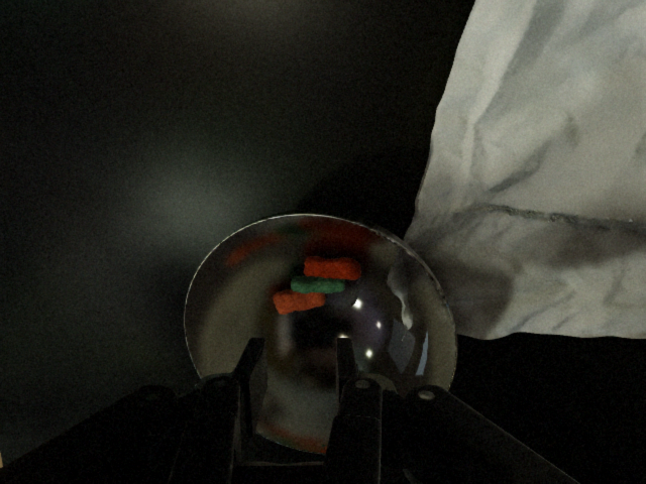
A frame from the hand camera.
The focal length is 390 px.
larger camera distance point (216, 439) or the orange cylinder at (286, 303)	orange cylinder at (286, 303)
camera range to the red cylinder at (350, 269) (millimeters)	208
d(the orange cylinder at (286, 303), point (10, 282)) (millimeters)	203
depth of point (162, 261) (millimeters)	241
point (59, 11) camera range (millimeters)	202
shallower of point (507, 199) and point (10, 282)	point (507, 199)
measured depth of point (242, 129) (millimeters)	205
